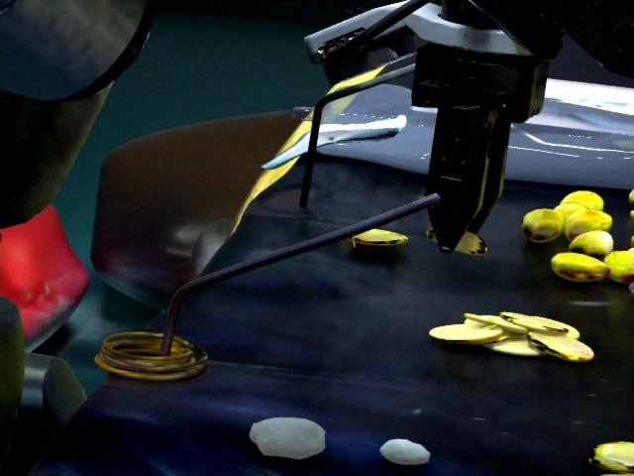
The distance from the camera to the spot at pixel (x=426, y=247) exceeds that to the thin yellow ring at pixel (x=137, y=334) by 270 millimeters.
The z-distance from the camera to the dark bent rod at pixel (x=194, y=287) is 1117 millimeters.
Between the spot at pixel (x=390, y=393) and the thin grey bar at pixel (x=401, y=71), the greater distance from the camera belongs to the thin grey bar at pixel (x=401, y=71).
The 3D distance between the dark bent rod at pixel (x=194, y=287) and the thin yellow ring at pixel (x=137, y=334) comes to 46 millimeters.
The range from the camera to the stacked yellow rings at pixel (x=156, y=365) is 1105 millimeters.
